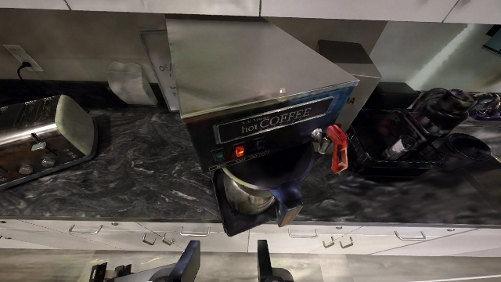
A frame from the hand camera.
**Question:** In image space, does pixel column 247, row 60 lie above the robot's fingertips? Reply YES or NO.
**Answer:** YES.

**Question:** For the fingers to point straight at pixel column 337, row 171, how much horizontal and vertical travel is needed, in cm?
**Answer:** The move is 13.8 centimetres to the right and 4.7 centimetres up.

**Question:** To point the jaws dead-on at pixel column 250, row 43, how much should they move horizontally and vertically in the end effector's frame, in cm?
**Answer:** To center pixel column 250, row 43 on the tool axis, the gripper moves 1.6 centimetres to the right and 25.7 centimetres up.

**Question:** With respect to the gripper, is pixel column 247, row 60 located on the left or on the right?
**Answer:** Hmm, right.

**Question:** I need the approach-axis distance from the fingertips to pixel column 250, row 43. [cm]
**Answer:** Something like 14.4 centimetres.

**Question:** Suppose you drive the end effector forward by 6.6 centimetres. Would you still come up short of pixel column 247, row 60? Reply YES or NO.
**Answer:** YES

